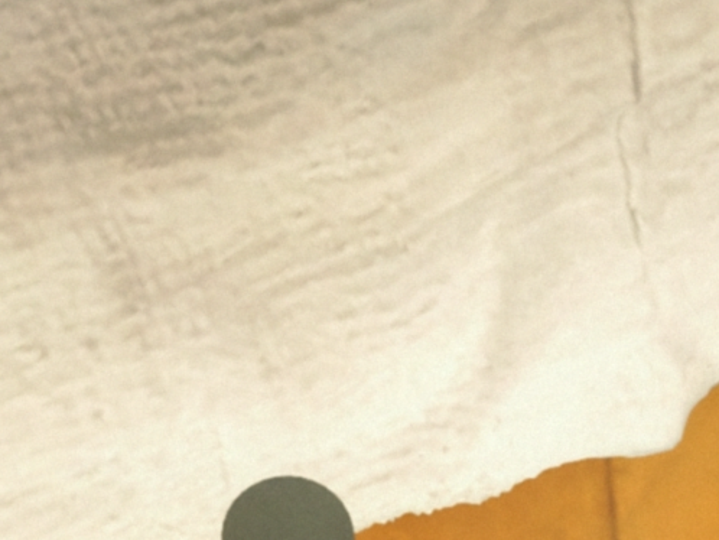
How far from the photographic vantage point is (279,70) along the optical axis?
0.28 metres

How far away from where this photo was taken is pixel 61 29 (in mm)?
275

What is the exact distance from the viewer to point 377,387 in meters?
0.33

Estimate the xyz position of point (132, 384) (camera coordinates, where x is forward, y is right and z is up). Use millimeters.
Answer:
(315, -44, -22)

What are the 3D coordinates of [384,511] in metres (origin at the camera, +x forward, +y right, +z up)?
(0.345, 0.005, -0.051)

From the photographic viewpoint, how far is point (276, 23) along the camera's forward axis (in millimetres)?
279

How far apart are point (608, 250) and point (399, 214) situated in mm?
44

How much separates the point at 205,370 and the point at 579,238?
76 millimetres

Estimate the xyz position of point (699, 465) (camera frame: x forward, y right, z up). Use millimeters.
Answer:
(388, 79, -46)

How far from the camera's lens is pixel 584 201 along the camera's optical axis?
0.31m

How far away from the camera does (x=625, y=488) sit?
0.39 metres

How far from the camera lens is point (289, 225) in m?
0.30

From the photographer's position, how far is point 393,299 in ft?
1.04

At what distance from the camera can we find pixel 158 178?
0.958ft
